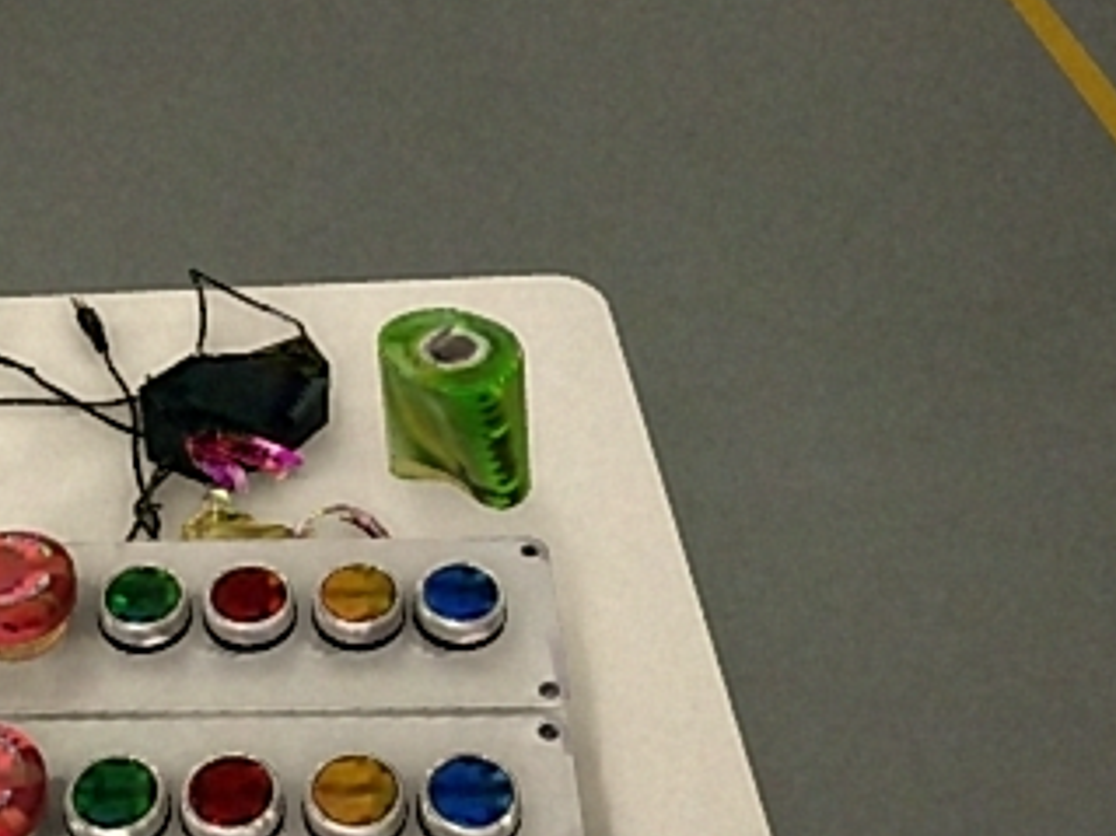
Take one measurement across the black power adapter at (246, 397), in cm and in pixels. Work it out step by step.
Physical span ≈ 6.8 cm
Edges: (172, 365), (319, 430)
Span in pixels = √((319 − 172)² + (430 − 365)²) = 161 px
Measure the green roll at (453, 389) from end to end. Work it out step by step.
Physical span ≈ 7.2 cm
Edges: (449, 308), (458, 485)
Span in pixels = √((458 − 449)² + (485 − 308)²) = 177 px
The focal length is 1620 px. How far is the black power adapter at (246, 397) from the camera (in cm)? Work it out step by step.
Distance = focal length × physical span / span in pixels = 1620 × 6.8 / 161 = 68.4 cm
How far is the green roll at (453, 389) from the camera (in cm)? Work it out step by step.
Distance = focal length × physical span / span in pixels = 1620 × 7.2 / 177 = 65.9 cm
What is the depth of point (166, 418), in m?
0.635
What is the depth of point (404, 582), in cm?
52.4
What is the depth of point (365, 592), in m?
0.506
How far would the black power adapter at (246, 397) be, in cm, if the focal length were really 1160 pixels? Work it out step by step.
Distance = focal length × physical span / span in pixels = 1160 × 6.8 / 161 = 49.0 cm
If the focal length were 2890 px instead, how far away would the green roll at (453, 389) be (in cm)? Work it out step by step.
Distance = focal length × physical span / span in pixels = 2890 × 7.2 / 177 = 117.6 cm
